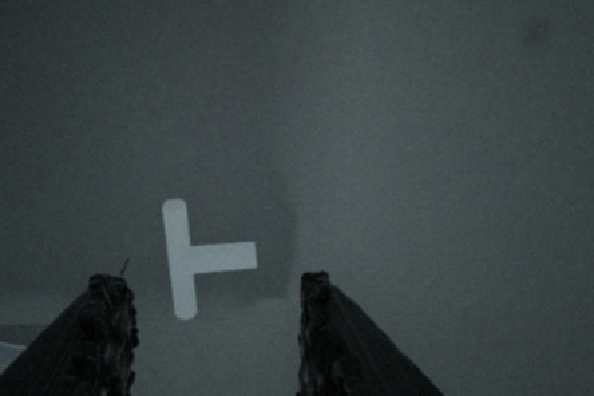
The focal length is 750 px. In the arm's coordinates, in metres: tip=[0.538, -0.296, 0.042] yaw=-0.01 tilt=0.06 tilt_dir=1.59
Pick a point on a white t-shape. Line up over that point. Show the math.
White t-shape: pixel (182, 269)
Going straight down, the gripper lands at: (215, 272)
Gap right in the image ≈ -0.005 m
Gap up in the image ≈ 0.003 m
Image right, in the arm's axes = (cos(yaw), sin(yaw)) = (cos(-0.01), sin(-0.01)) = (1.000, -0.010)
Image up, in the arm's axes = (-sin(yaw), cos(yaw)) = (0.010, 1.000)
Move = gap right × image right + gap up × image up = -0.005 × (1.000, -0.010) + 0.003 × (0.010, 1.000) = (-0.005, 0.003) m
Target = tip + move = (0.538, -0.296) + (-0.005, 0.003) = (0.533, -0.293) m
Distance to move = √((-0.005)² + 0.003²) = 0.006 m
Lined up before the move (within 0.02 m)? 0.006 < 0.02, so yes
